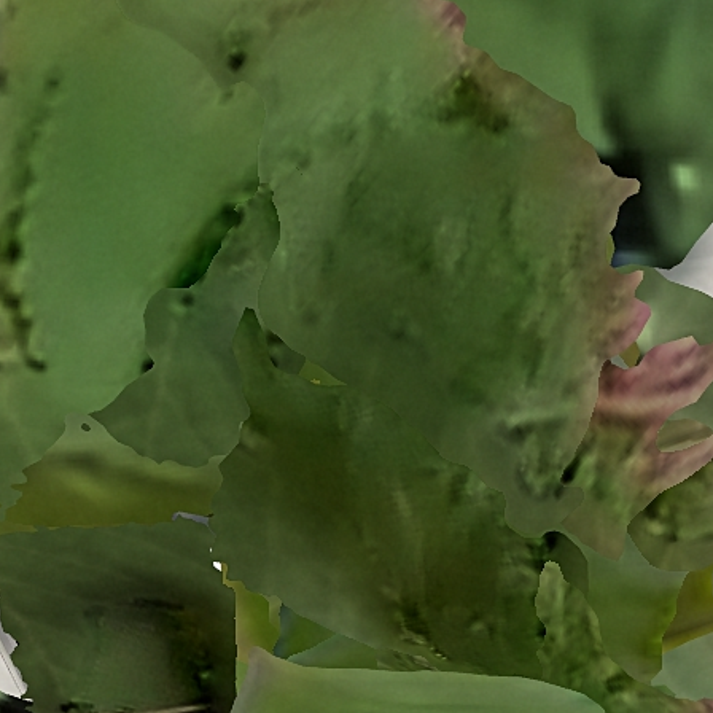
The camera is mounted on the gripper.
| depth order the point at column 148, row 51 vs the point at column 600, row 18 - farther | The point at column 600, row 18 |
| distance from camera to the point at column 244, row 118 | 0.097 m |
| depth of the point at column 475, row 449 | 0.106 m |
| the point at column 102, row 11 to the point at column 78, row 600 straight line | 0.081 m |
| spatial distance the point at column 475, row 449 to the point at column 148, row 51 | 0.057 m |
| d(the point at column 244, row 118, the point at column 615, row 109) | 0.067 m |
